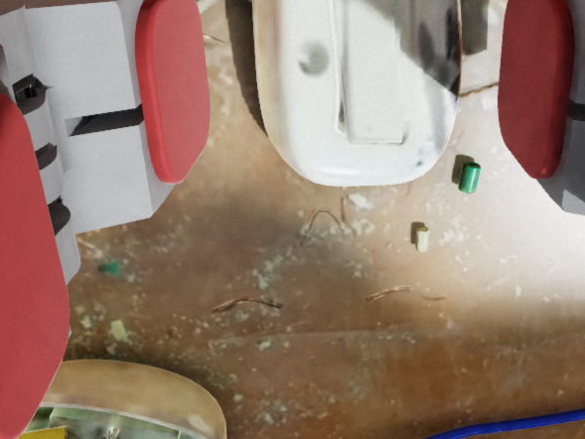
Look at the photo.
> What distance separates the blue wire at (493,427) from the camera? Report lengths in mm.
208
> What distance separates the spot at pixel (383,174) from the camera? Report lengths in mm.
150
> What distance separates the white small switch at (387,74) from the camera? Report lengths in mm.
135
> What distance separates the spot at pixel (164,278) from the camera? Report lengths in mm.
190
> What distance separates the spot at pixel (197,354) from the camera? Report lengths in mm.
201
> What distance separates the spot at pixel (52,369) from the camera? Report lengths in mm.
75
